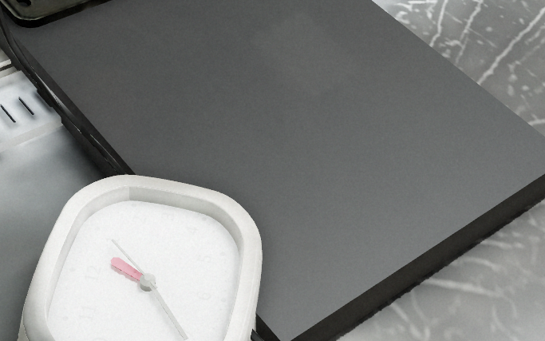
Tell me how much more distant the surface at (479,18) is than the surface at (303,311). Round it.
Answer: 20 cm
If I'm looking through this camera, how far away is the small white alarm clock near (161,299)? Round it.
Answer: 35 cm
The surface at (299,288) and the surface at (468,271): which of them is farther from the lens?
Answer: The surface at (468,271)
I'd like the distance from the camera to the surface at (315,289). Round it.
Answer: 37 cm
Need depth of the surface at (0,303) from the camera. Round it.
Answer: 38 cm
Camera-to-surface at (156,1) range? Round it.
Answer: 49 cm
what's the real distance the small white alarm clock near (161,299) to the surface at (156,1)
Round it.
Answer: 21 cm
